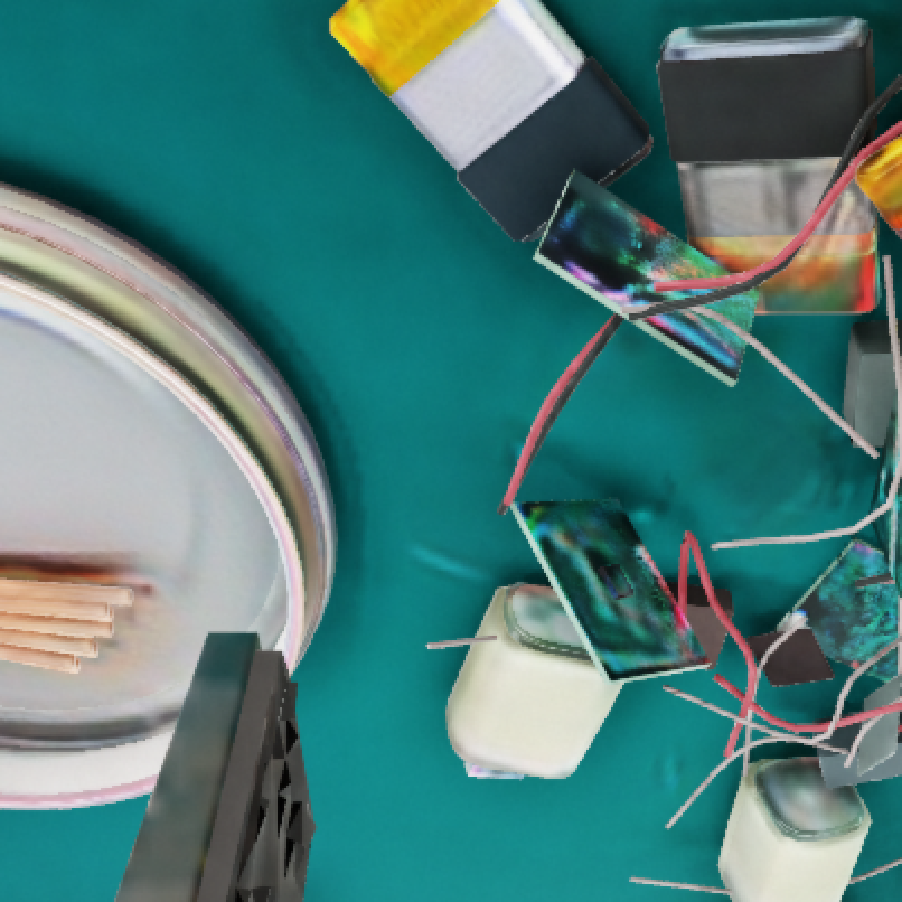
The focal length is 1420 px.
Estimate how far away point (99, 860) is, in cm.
23.7
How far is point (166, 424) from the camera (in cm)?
17.5
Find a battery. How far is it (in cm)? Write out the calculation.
Location: (547, 117)
Edge pixels: (425, 138), (559, 23)
Size in the image = √((559 - 425)² + (138 - 23)²) = 177 px
Real size ≈ 1.9 cm
Depth = focal length · real size / size in the image = 1420 · 1.9 / 177 = 15.2 cm
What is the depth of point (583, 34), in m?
0.147
